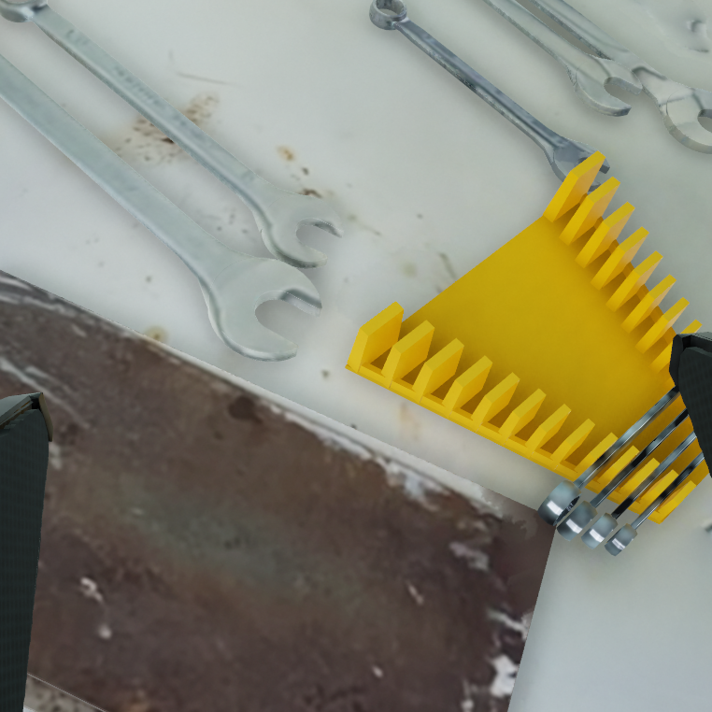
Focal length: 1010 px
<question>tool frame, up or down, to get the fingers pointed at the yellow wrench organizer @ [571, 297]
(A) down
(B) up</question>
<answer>(A) down</answer>
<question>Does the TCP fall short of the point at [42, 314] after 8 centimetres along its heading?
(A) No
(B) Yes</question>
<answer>(B) Yes</answer>
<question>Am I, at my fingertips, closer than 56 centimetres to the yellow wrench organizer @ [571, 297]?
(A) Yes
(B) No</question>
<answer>(A) Yes</answer>
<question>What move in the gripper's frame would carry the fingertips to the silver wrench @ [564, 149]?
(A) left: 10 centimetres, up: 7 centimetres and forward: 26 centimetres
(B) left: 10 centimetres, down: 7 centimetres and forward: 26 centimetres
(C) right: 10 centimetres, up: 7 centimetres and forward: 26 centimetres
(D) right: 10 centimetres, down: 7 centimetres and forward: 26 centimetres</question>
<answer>(D) right: 10 centimetres, down: 7 centimetres and forward: 26 centimetres</answer>
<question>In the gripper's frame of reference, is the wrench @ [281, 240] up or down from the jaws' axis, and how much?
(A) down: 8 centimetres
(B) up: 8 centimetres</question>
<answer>(A) down: 8 centimetres</answer>
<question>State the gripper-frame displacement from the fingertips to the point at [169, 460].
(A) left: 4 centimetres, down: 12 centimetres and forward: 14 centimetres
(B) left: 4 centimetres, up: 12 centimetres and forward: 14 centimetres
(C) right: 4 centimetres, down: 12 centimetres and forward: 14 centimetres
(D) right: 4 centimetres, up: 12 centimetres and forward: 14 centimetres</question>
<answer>(A) left: 4 centimetres, down: 12 centimetres and forward: 14 centimetres</answer>
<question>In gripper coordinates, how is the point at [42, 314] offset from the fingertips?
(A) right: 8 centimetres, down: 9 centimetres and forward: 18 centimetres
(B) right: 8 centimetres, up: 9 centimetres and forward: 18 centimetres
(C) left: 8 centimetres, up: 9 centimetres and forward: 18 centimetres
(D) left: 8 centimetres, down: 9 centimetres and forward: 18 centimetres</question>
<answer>(D) left: 8 centimetres, down: 9 centimetres and forward: 18 centimetres</answer>
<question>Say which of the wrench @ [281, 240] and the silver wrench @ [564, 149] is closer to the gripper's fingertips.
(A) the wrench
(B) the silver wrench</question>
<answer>(A) the wrench</answer>
